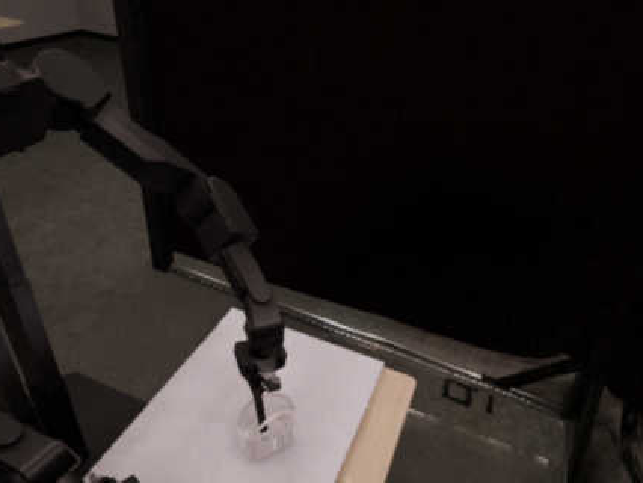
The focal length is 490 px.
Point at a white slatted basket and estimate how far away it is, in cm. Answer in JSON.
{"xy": [251, 433], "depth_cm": 116.2}
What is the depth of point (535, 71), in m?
1.630
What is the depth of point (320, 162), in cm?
204.2
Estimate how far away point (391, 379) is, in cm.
136.9
